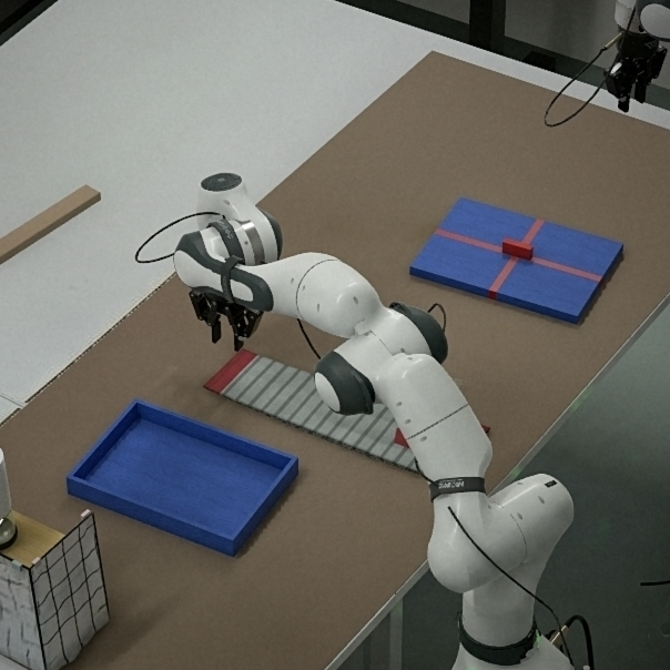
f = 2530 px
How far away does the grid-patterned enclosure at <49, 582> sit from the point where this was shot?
3.81 meters

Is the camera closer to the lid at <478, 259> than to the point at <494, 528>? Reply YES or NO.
NO

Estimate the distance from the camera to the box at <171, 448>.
4.29 meters

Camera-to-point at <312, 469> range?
4.26 meters

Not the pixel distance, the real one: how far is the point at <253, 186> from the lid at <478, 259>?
0.49 meters

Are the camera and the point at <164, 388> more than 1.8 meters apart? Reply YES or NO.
YES

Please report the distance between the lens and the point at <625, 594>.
5.00 meters

